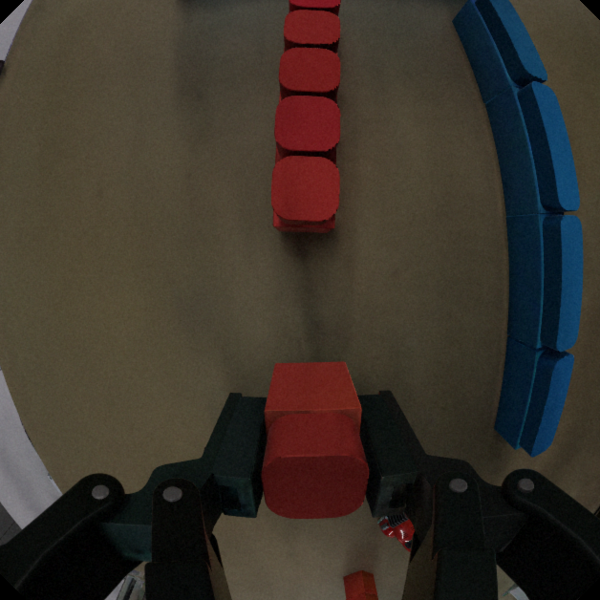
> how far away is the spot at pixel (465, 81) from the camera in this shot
roughly 5.9in
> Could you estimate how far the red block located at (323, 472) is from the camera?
roughly 2.5in
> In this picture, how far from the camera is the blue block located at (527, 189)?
roughly 5.5in
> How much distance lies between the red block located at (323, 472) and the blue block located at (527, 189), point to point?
roughly 8.2in
